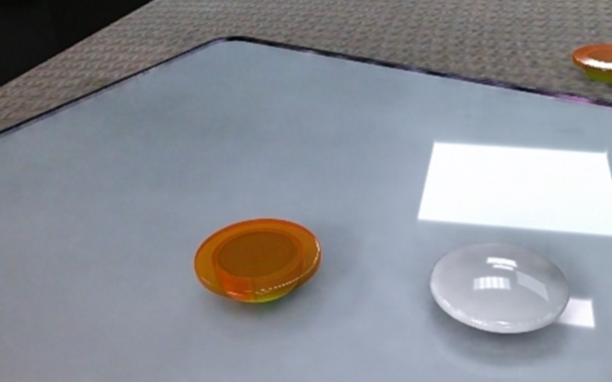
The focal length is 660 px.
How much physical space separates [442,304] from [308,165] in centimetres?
8.3

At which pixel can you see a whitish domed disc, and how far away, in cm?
(478,282), 13.8 cm

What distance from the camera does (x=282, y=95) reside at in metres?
0.261

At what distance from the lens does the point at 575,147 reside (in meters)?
0.209

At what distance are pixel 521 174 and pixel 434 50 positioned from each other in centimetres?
12.5

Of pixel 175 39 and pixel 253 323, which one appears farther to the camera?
pixel 175 39

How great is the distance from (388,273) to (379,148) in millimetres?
66

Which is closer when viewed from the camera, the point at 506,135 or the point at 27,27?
the point at 506,135

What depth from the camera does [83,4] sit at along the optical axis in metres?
0.499

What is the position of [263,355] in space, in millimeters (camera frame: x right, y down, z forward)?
(-9, 35, 139)

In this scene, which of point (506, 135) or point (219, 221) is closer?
point (219, 221)

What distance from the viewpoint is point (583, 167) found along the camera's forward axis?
19.8 cm

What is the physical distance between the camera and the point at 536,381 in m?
0.128

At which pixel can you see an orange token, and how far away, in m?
(250, 259), 0.154 m

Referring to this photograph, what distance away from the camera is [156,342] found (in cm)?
14.5

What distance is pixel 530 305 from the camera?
0.134m

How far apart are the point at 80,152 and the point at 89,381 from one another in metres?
0.112

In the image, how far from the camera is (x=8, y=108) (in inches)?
11.03

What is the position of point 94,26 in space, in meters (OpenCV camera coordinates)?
(-0.162, -0.127, 0.515)
